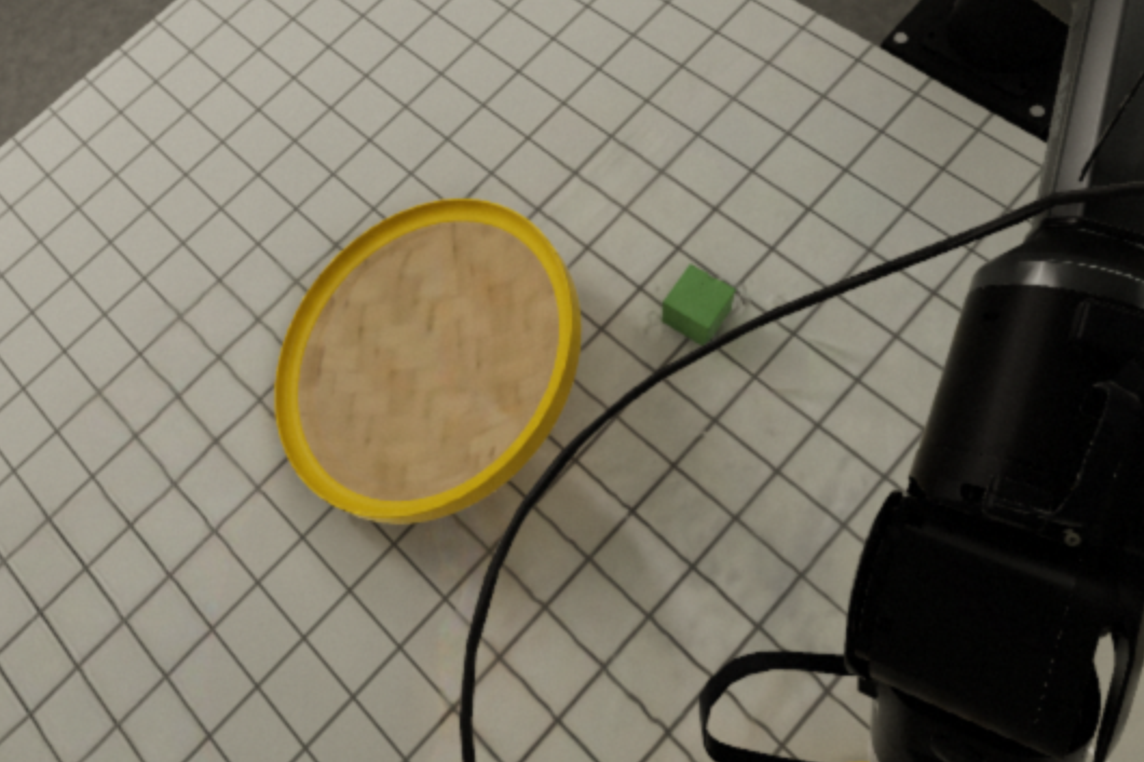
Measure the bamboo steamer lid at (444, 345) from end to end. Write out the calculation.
Physical size ≈ 21.8 cm
Opposite edges: (306, 484), (548, 242)
Size in the image = √((548 - 306)² + (484 - 242)²) = 342 px
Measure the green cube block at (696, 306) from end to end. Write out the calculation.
Physical size ≈ 4.2 cm
Opposite edges: (681, 331), (713, 278)
Size in the image = √((713 - 681)² + (331 - 278)²) = 62 px
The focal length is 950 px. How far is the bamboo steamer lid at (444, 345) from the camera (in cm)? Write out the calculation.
Depth = focal length × physical size / size in the image = 950 × 21.8 / 342 = 60.6 cm
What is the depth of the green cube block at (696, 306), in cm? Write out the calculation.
Depth = focal length × physical size / size in the image = 950 × 4.2 / 62 = 64.4 cm
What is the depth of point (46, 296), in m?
0.730
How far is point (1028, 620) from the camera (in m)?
0.228
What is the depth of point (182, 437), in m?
0.662
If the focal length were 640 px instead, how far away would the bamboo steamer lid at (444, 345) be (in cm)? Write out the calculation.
Depth = focal length × physical size / size in the image = 640 × 21.8 / 342 = 40.8 cm
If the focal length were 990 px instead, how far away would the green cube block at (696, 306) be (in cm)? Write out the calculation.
Depth = focal length × physical size / size in the image = 990 × 4.2 / 62 = 67.1 cm
